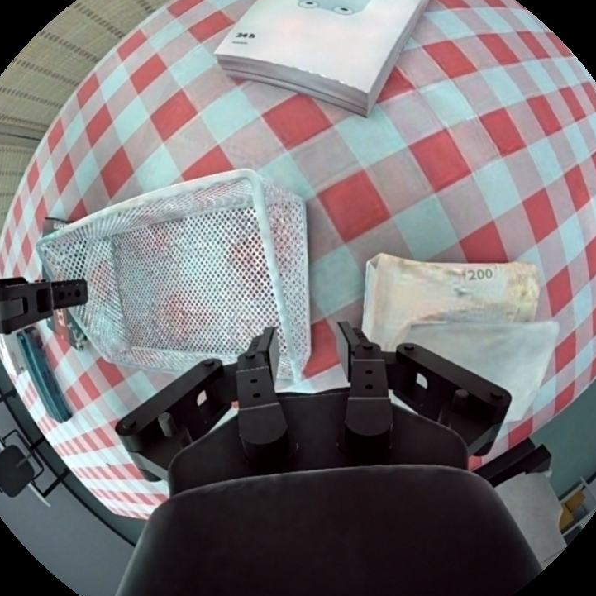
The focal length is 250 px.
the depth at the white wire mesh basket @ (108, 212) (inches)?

Around 3.8 inches.

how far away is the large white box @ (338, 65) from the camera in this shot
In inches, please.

It's about 4.5 inches away.

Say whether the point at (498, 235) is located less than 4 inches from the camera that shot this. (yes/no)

No

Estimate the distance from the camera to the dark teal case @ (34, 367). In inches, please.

Maybe 9.8 inches.

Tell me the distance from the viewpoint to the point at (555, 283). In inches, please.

Roughly 6.1 inches from the viewpoint.

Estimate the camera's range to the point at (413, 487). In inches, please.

Maybe 0.9 inches.

